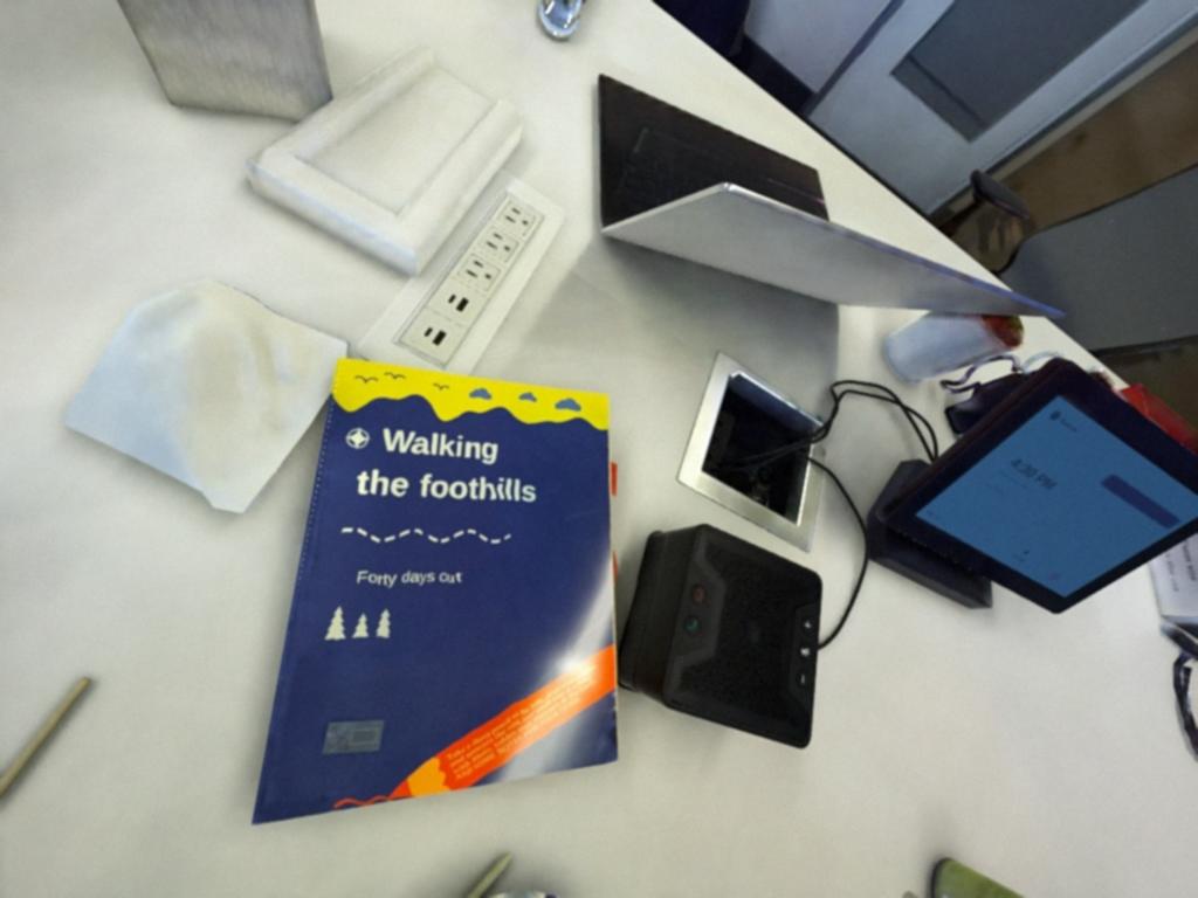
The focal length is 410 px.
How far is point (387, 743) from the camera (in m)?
0.214
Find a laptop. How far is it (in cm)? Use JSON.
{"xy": [723, 222], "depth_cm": 28.5}
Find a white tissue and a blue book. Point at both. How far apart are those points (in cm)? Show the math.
White tissue: at (240, 372), depth ≈ 24.7 cm
Blue book: at (460, 484), depth ≈ 26.4 cm
Difference in the image plane ≈ 14.4 cm
Depth difference = 26.4 - 24.7 = 1.7 cm
Distance = sqrt(difference in the image plane^2 + depth difference^2) = sqrt(14.4^2 + 1.7^2) = 14.5 cm
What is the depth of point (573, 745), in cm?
24.3
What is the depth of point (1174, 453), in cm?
34.2
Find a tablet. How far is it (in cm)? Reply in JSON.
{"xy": [1073, 522], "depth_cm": 38.0}
